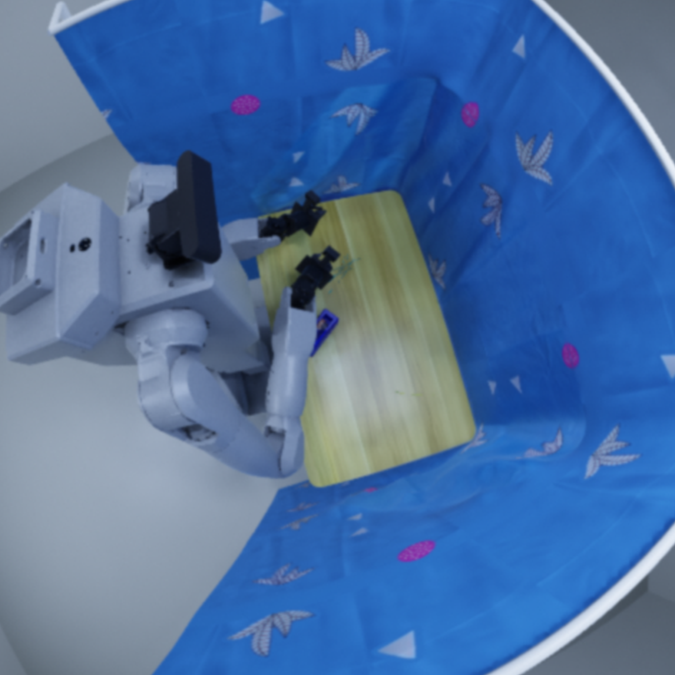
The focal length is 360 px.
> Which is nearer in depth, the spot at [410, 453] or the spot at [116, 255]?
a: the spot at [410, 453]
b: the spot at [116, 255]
b
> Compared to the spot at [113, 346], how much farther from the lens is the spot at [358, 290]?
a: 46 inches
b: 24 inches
b
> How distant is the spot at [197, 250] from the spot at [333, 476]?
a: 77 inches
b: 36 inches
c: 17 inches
b
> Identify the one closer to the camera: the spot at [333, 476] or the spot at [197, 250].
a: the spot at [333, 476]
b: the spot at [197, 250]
b
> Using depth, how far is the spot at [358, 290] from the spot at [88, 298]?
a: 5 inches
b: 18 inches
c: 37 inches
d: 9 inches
c
